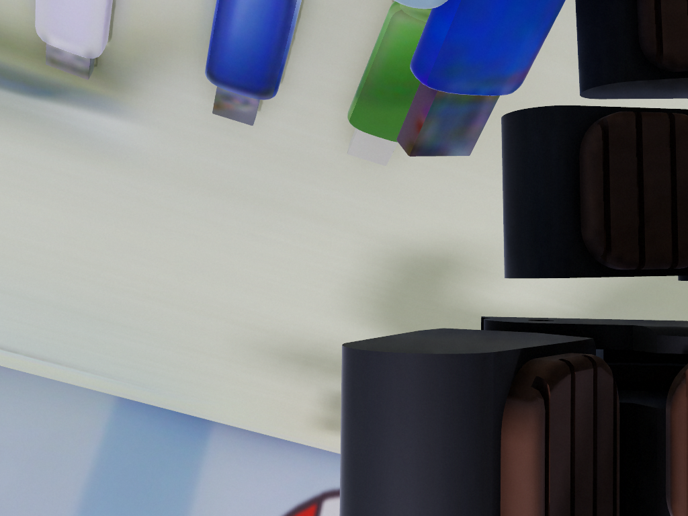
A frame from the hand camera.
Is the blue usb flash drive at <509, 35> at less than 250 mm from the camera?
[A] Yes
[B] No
[A]
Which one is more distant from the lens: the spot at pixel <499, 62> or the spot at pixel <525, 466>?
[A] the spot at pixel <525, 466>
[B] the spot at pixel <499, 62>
[B]
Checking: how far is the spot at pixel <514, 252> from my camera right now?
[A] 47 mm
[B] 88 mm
[B]
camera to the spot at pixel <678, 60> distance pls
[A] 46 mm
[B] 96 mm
[B]
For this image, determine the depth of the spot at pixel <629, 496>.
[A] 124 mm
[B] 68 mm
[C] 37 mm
[B]
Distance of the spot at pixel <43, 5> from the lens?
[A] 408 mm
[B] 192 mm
[B]
